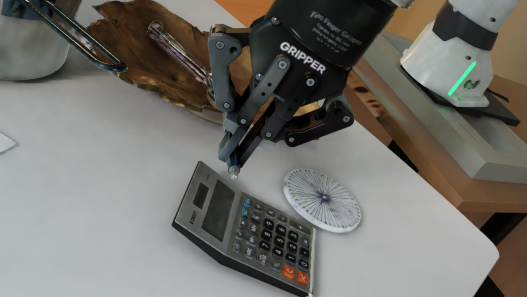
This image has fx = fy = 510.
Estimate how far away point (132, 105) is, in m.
0.567
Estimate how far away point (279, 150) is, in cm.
65.5
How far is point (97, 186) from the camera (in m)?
0.451
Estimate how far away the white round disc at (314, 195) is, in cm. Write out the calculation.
Real size: about 10.1 cm
Endpoints: (286, 176), (357, 224)
Apparent size = sqrt((357 - 286)^2 + (224 - 176)^2) = 86 px
Distance from the camera = focal length * real size / apparent size = 510 * 10.1 / 86 = 59.9 cm
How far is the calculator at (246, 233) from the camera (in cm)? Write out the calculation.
Real size: about 14.3 cm
Endpoints: (183, 196), (314, 273)
Apparent size = sqrt((314 - 183)^2 + (273 - 196)^2) = 152 px
Distance from the camera = focal length * real size / apparent size = 510 * 14.3 / 152 = 48.0 cm
